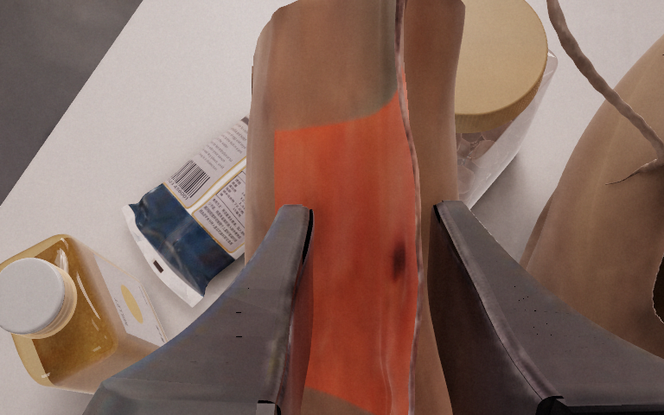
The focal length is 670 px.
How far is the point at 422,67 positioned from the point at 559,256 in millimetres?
191

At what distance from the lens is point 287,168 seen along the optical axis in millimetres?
160

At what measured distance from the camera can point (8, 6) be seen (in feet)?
2.956

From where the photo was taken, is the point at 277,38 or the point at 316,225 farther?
the point at 277,38

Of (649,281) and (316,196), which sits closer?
(316,196)

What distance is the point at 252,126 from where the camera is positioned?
199 mm

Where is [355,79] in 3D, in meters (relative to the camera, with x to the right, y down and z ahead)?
(0.005, -0.027, 0.141)

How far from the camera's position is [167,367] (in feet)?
0.275

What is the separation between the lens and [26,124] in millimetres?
1040

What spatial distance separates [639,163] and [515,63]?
13.6 cm

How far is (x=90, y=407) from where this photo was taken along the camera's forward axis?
7.7cm

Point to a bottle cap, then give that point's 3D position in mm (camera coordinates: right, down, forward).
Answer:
(42,282), at (-155, 40, 358)

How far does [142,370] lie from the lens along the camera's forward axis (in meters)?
0.083

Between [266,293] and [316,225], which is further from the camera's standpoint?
[316,225]

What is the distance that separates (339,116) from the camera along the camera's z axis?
0.474 ft

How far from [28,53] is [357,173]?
97.4cm

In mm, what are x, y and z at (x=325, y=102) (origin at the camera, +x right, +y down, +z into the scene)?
(-1, -23, 147)

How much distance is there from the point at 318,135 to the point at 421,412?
0.066 m
